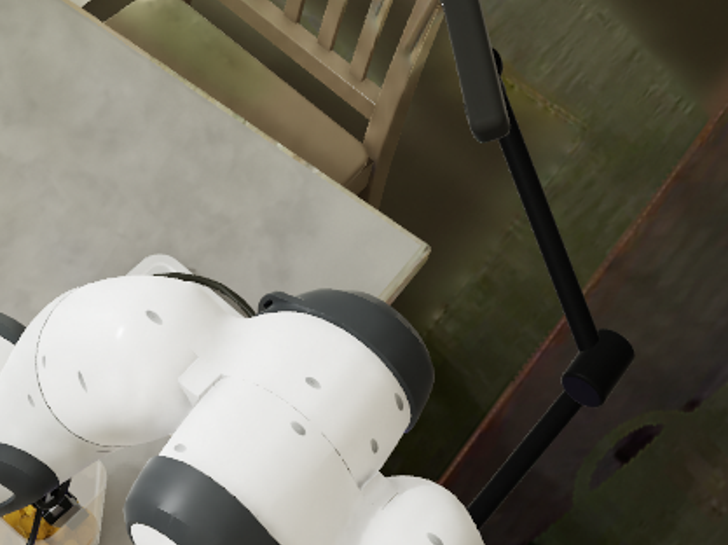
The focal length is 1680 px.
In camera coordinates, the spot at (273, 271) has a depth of 1.82 m.
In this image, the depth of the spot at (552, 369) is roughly 2.67 m.
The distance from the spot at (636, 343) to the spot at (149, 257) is 1.17 m.
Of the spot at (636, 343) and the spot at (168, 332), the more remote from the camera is the spot at (636, 343).
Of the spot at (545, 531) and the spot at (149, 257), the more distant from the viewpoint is the spot at (545, 531).
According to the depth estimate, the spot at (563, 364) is 2.68 m from the camera.
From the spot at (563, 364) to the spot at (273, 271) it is 0.97 m.
